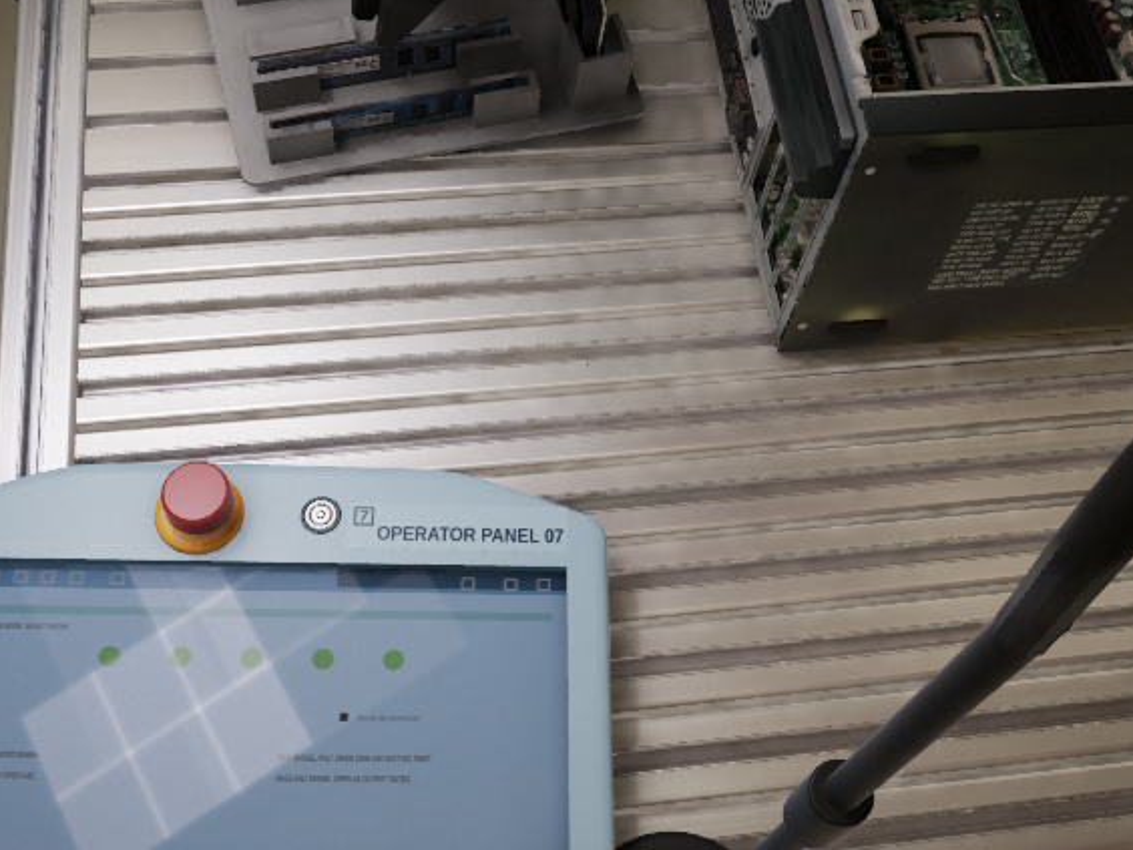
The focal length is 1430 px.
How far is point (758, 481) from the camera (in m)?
0.679
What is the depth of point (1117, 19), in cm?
79.9
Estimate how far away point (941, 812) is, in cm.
60.7
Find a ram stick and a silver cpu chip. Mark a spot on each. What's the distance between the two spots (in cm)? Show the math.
Ram stick: pixel (424, 51), depth ≈ 75.7 cm
Silver cpu chip: pixel (951, 55), depth ≈ 78.3 cm
Difference across the image ≈ 28.6 cm
Depth difference = 78.3 − 75.7 = 2.6 cm
Total distance = √(difference across the image² + depth difference²) = √(28.6² + 2.6²) = 28.7 cm
